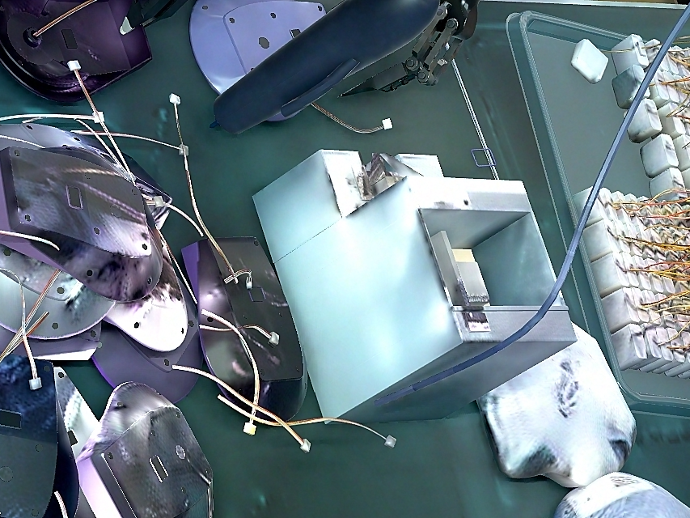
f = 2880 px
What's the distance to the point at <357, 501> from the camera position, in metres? Approximately 2.1 m.
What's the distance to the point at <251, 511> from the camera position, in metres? Approximately 2.0 m.
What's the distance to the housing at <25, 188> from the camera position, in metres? Approximately 1.8 m.
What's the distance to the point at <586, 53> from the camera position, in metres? Approximately 2.5 m.
